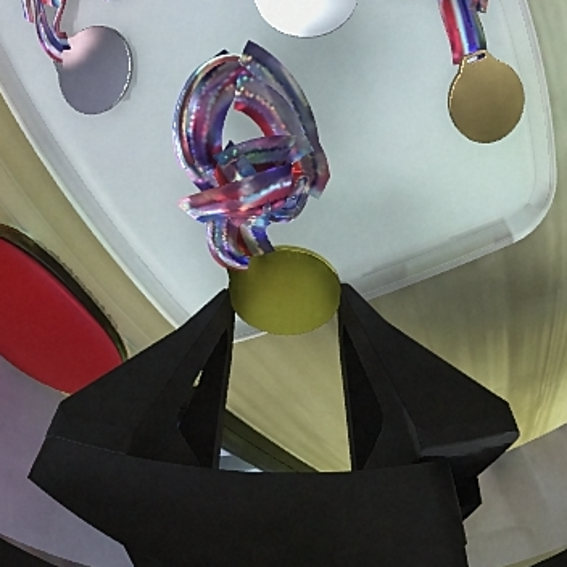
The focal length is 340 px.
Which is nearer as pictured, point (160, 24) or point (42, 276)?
point (160, 24)

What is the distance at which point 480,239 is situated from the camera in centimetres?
15.6

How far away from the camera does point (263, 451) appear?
0.958ft

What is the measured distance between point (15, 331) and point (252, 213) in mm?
260

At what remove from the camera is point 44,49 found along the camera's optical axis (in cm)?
10.0

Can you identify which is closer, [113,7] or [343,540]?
[343,540]

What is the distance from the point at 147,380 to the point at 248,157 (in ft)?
0.17

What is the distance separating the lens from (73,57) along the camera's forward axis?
0.10 meters

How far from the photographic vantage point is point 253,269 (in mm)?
110

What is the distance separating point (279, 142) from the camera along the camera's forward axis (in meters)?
0.06

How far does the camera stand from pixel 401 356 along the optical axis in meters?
0.07

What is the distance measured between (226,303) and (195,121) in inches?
2.29

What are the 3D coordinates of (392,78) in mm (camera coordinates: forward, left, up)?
(114, -44, 82)

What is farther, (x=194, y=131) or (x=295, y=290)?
(x=295, y=290)

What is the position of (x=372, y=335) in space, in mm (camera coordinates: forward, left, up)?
(77, -21, -12)

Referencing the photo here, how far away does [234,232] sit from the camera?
0.09 m

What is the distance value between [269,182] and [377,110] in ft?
0.29
